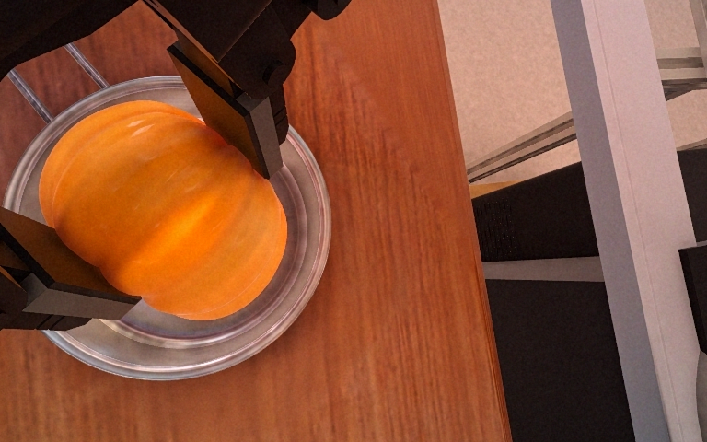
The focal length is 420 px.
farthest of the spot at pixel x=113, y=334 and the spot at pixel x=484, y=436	The spot at pixel x=484, y=436.
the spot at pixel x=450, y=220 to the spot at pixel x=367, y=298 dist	2.1 inches.
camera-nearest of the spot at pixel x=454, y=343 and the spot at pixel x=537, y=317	The spot at pixel x=454, y=343.
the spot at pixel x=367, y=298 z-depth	7.0 inches.
